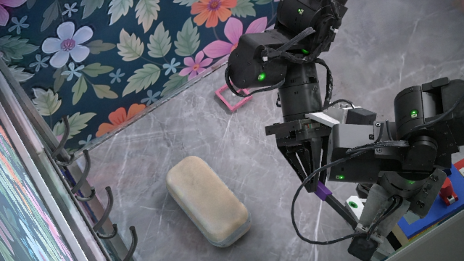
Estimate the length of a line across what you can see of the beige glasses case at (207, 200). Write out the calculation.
True span ~ 7.6 cm
Edges: (189, 216), (226, 185)
Apparent span = sqrt((226 - 189)**2 + (216 - 185)**2) = 48 px
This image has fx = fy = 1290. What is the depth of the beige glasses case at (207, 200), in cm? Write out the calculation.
Depth = focal length * true span / apparent span = 1290 * 7.6 / 48 = 204.2 cm
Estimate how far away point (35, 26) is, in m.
2.083
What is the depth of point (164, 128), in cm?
217.2
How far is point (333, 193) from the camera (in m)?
1.968
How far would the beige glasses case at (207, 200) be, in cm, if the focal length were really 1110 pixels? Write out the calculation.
Depth = focal length * true span / apparent span = 1110 * 7.6 / 48 = 175.8 cm
